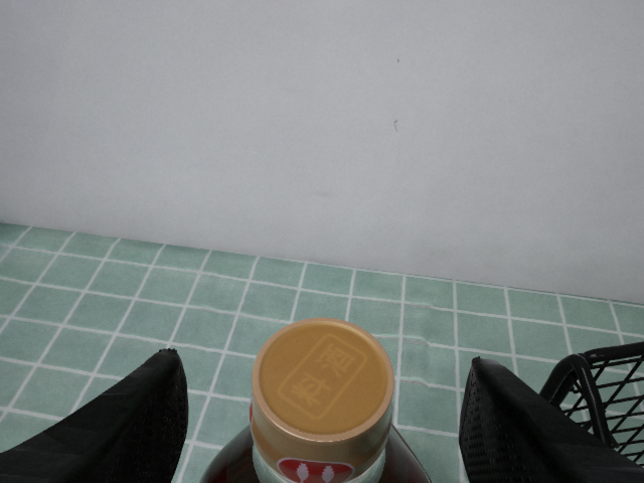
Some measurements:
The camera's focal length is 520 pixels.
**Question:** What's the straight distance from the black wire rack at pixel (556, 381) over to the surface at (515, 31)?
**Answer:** Around 256 mm

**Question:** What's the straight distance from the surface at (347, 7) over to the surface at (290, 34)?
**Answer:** Around 44 mm

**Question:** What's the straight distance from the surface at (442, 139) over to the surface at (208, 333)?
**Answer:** Around 247 mm

